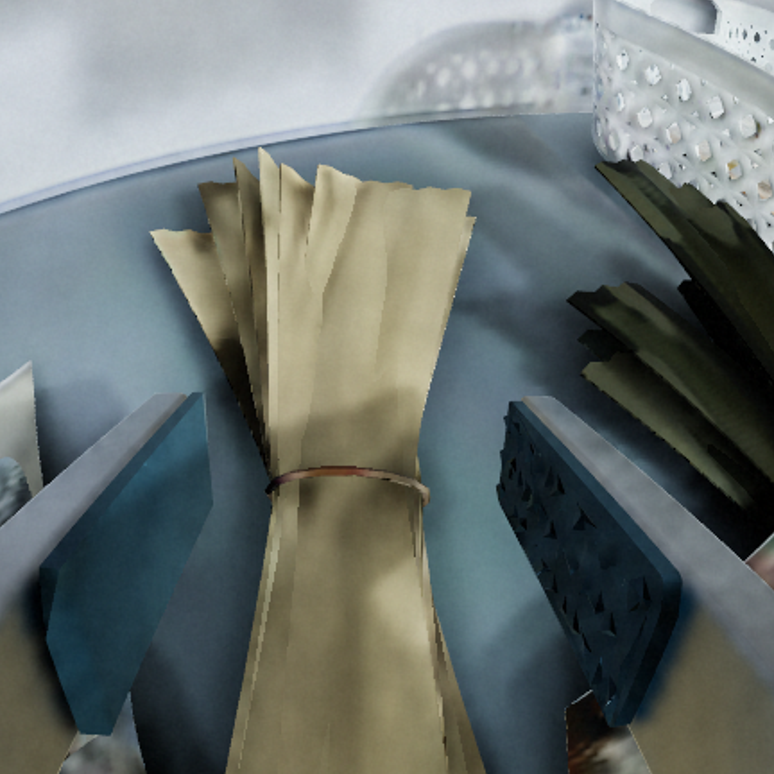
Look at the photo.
> Relative to the hand, does the white basket at (631, 103) fall on the left or right?
Right.
> Q: lateral offset of the spot at (199, 318) from the end effector's fingertips. Use centimeters.
Left 3.7 cm.
> how far ahead of the gripper tips is the white basket at (631, 103) along its axis
Use centimeters.
10.7 cm.
> how far do the fingers have to go forward to get to the spot at (199, 318)
Use centimeters.
4.9 cm.
